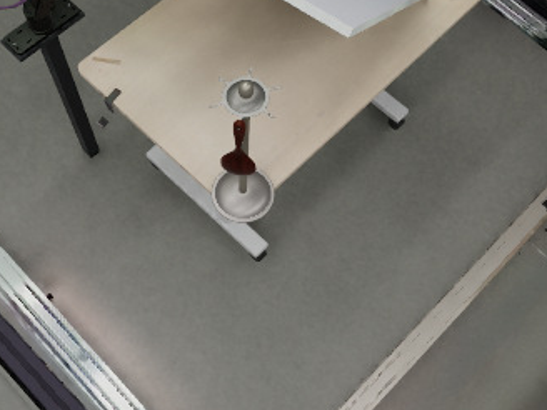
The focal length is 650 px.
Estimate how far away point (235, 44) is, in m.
1.709
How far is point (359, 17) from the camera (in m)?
1.192
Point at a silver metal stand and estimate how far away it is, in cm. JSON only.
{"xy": [227, 195], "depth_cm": 153.0}
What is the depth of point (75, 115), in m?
2.024
